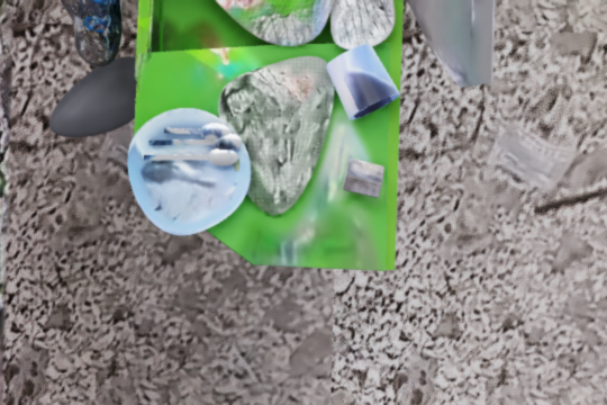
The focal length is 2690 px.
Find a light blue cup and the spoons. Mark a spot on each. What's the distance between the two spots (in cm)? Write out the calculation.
Light blue cup: at (351, 79), depth ≈ 445.3 cm
Spoons: at (226, 153), depth ≈ 449.0 cm
Gap across the image ≈ 24.1 cm
Depth gap = 449.0 - 445.3 = 3.7 cm
Straight-line distance = √(gap across the image² + depth gap²) = √(24.1² + 3.7²) = 24.4 cm
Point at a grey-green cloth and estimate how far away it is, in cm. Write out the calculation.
Pixel: (271, 120)
Edges: (264, 66), (307, 183)
Apparent size = √((307 - 264)² + (183 - 66)²) = 125 px
Actual size ≈ 20.8 cm
Depth = focal length · actual size / apparent size = 2690 · 20.8 / 125 = 447.6 cm
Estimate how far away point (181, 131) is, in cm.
449.0
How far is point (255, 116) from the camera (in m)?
4.497
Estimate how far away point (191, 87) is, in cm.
453.0
